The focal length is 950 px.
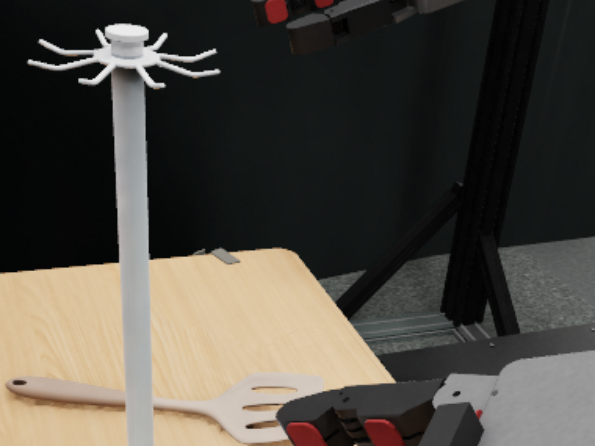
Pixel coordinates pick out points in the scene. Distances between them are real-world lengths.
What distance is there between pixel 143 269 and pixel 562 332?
1052 mm

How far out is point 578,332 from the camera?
152.9cm

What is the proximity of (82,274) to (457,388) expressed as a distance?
65.9 centimetres

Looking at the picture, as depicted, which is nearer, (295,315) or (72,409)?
(72,409)

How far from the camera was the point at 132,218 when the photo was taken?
24.19 inches

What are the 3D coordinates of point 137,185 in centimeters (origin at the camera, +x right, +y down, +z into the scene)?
(-10.1, -2.3, 60.6)

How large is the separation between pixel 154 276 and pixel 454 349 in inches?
20.38

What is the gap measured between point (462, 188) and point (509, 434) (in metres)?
1.68

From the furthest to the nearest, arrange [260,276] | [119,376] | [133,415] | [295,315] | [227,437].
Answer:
[260,276]
[295,315]
[119,376]
[227,437]
[133,415]

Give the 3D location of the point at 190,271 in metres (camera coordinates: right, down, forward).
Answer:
(-0.134, 0.062, 1.196)

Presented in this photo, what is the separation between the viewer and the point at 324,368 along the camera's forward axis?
102.4cm

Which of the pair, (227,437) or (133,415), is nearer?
(133,415)

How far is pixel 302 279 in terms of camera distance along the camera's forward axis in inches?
47.34

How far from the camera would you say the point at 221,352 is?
3.396 ft

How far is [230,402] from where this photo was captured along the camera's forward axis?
3.034 ft

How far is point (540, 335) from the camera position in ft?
4.95

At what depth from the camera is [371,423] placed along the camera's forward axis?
2.117 feet
